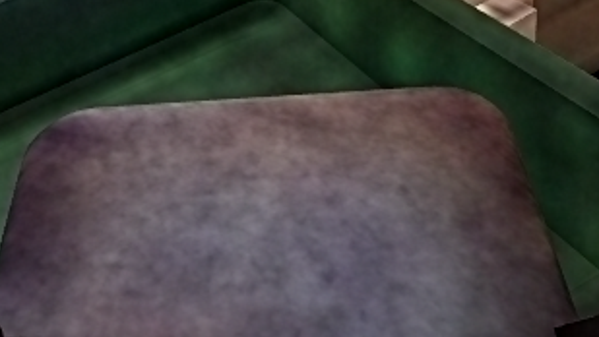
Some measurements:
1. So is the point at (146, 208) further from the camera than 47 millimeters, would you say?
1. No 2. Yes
2
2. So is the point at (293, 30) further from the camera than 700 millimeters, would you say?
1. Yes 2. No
2
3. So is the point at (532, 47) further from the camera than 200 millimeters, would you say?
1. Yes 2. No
1
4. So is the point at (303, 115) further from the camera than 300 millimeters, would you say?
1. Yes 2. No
2
